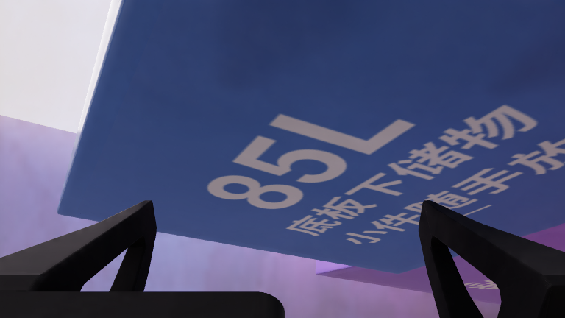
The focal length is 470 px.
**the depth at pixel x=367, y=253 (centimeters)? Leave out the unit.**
38.4

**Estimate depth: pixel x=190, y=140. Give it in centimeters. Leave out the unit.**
22.5

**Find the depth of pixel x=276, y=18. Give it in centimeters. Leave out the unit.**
15.2

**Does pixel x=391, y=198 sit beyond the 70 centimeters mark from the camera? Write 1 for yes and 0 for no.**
0

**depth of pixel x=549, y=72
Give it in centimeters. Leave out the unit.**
17.2

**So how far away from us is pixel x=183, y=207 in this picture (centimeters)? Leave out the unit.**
30.2

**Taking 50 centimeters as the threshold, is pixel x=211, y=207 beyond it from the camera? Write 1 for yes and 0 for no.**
0

